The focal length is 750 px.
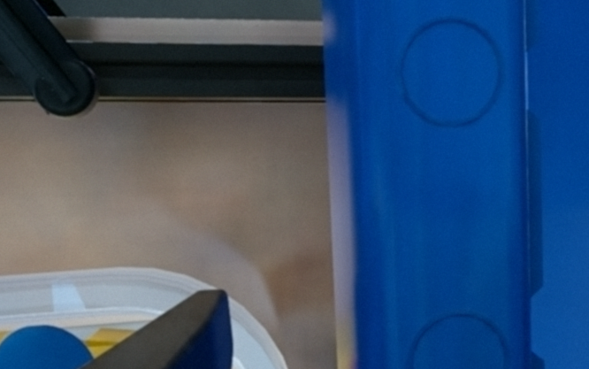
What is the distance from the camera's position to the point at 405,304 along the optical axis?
3.02 inches

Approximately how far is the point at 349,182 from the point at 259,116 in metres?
0.222

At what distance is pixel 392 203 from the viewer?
0.251 ft

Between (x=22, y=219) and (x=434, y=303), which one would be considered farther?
(x=22, y=219)

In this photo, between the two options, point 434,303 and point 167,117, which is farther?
point 167,117

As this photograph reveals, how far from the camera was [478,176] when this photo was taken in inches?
3.01

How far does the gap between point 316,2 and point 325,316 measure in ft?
2.850

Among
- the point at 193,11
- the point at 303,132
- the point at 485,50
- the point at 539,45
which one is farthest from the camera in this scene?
the point at 193,11

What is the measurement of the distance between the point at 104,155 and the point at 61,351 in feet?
0.363

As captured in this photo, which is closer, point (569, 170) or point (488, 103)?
point (488, 103)

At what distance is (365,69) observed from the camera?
77 millimetres

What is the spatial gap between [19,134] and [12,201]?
26 mm

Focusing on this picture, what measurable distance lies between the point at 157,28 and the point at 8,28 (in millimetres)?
62

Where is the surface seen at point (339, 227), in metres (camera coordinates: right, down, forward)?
(0.005, 0.005, 0.088)

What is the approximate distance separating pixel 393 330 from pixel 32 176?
0.244m

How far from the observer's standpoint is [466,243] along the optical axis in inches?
3.02

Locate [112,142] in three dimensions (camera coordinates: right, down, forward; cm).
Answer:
(-7.0, -1.6, 29.6)

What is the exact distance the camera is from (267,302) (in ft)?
0.977

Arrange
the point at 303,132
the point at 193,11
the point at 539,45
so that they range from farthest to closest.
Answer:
the point at 193,11
the point at 303,132
the point at 539,45

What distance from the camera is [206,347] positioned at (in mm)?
91

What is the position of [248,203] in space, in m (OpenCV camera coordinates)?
(-0.018, 0.007, 0.298)

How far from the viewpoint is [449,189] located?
7.6cm

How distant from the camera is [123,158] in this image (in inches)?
11.66
